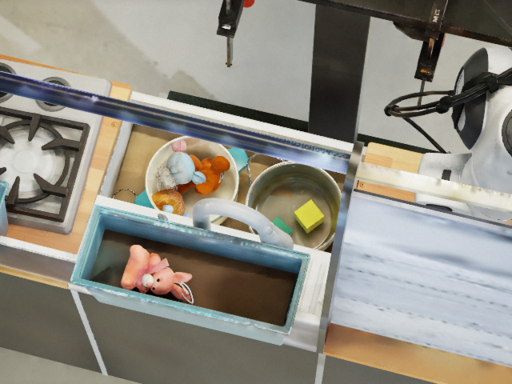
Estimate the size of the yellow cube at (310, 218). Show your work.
Physical size ≈ 3.5 cm
Edges: (301, 206), (316, 226)
Apparent size = √((316 - 301)² + (226 - 206)²) = 25 px
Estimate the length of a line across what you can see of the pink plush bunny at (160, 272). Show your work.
Physical size ≈ 7.9 cm
Edges: (126, 266), (190, 279)
Apparent size = √((190 - 126)² + (279 - 266)²) = 65 px
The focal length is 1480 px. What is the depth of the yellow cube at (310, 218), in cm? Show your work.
Distance from the camera = focal length × physical size / apparent size = 1480 × 3.5 / 25 = 207.2 cm
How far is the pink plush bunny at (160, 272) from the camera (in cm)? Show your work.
Distance from the camera = focal length × physical size / apparent size = 1480 × 7.9 / 65 = 179.9 cm
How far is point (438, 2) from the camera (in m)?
1.798
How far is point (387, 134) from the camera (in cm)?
257.7
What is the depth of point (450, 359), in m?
1.836
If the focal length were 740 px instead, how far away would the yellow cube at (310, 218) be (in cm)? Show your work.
Distance from the camera = focal length × physical size / apparent size = 740 × 3.5 / 25 = 103.6 cm
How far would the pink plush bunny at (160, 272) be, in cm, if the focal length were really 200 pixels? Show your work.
Distance from the camera = focal length × physical size / apparent size = 200 × 7.9 / 65 = 24.3 cm
